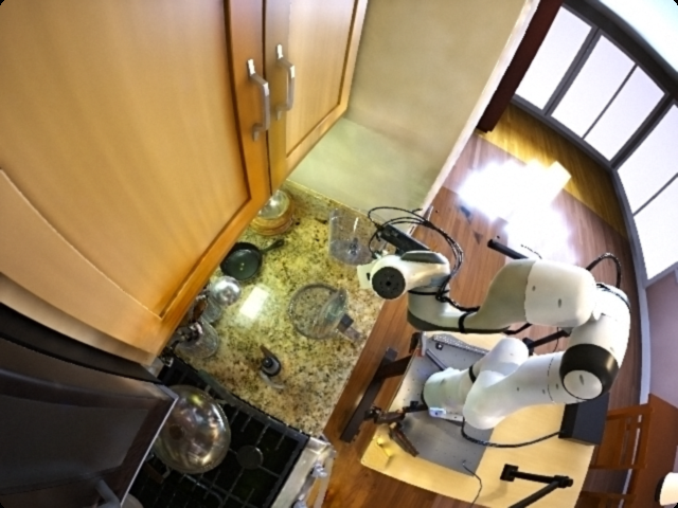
the silver ladle at column 230, row 290 depth (from camera) (millimeters):
724
the stove at column 264, row 420 distance to camera (millimeters):
758
closest to lens, the silver utensil holder at column 207, row 342 or point column 140, row 134:
point column 140, row 134
range the silver ladle at column 230, row 290 to the stove at column 264, row 420 (millimeters):
414
the food pusher at column 326, row 311 distance from viewpoint (millimeters):
833
